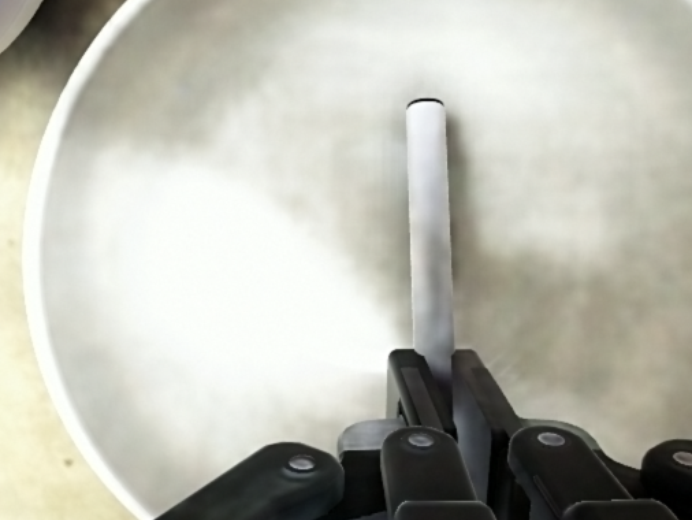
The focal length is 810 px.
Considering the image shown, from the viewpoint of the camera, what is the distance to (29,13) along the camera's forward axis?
0.172 m

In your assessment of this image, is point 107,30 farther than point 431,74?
No

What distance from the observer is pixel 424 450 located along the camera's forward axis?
11.9 centimetres

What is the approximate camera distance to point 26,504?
8.42 inches

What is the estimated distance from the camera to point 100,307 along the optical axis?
0.550 ft

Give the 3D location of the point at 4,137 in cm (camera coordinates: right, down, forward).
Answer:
(-8.1, -2.9, 18.9)

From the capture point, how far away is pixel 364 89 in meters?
0.185

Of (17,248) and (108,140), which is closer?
(108,140)

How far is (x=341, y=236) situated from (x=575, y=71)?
0.063 meters

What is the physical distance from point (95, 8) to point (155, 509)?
112 millimetres

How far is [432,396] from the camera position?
143 millimetres

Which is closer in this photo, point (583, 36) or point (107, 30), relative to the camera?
point (107, 30)

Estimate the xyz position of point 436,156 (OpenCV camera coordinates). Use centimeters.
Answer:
(1.9, -2.1, 16.8)

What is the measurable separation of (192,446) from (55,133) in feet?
0.254

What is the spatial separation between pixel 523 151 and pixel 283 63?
0.059 metres

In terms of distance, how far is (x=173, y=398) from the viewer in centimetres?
18.2

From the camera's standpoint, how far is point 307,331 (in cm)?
19.9
